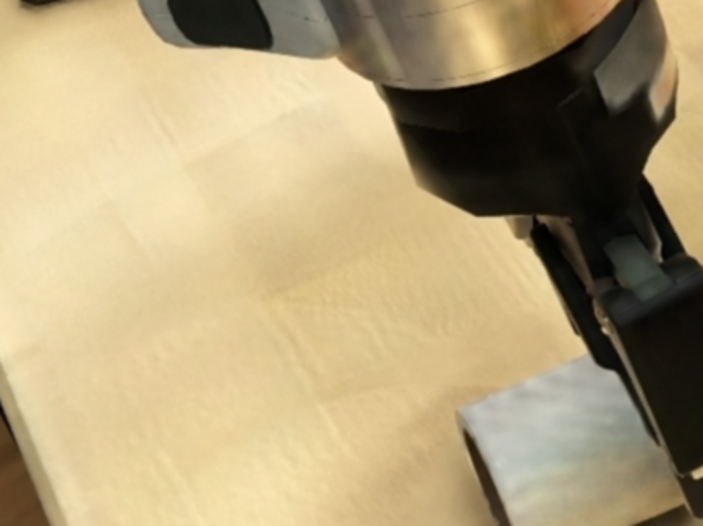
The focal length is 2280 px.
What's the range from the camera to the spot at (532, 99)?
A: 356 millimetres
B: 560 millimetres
B
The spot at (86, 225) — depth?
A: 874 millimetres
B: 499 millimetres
A
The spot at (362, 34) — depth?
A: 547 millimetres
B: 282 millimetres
A
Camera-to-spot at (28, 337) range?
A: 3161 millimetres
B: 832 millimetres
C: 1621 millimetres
B
